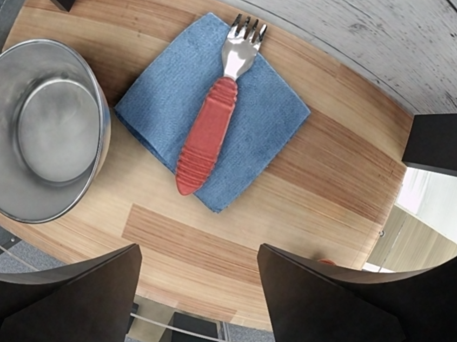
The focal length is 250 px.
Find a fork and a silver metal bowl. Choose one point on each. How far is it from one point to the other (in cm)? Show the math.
Fork: pixel (241, 58), depth ≈ 16.1 cm
Silver metal bowl: pixel (26, 93), depth ≈ 16.4 cm
Gap across the image ≈ 17.2 cm
Depth gap = 16.4 − 16.1 = 0.3 cm
Distance = √(gap across the image² + depth gap²) = √(17.2² + 0.3²) = 17.2 cm
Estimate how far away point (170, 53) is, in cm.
16.1
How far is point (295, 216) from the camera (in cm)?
18.8
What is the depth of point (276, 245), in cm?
19.2
